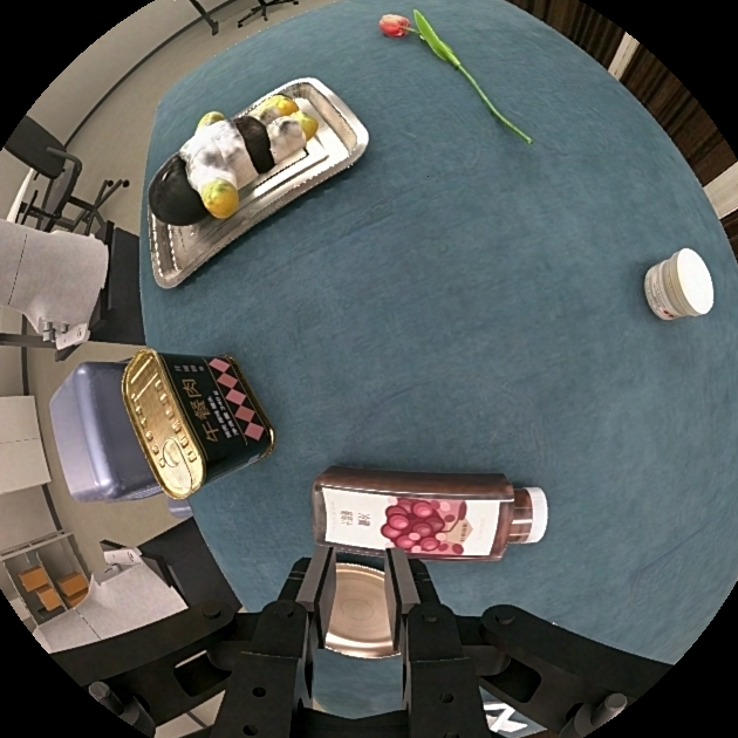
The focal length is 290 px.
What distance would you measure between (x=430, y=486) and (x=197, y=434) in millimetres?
146

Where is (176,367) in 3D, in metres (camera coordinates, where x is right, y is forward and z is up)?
(-0.126, 0.164, 0.001)

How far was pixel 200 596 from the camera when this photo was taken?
285 mm

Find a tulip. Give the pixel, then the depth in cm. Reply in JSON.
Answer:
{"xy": [438, 47], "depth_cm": 18.9}

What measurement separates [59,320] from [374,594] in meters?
0.503

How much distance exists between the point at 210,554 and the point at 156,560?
9.9 centimetres

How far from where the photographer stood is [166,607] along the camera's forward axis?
22.9 cm

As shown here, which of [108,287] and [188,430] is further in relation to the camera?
[108,287]

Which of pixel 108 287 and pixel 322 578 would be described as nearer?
pixel 322 578

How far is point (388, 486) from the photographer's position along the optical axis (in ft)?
0.573

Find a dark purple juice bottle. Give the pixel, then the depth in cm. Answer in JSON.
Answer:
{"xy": [359, 494], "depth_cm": 17.4}

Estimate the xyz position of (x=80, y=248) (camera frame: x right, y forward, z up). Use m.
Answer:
(-0.398, 0.240, 0.167)

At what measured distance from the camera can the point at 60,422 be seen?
283mm

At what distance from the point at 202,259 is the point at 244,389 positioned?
0.130 meters

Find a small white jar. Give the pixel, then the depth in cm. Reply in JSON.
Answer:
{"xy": [661, 295], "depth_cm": 14.7}

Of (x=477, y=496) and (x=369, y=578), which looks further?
(x=369, y=578)

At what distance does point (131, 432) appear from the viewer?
0.331 meters

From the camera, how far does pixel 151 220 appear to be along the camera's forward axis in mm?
252

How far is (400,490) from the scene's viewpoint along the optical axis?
0.563ft

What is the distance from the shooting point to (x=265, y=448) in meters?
0.217
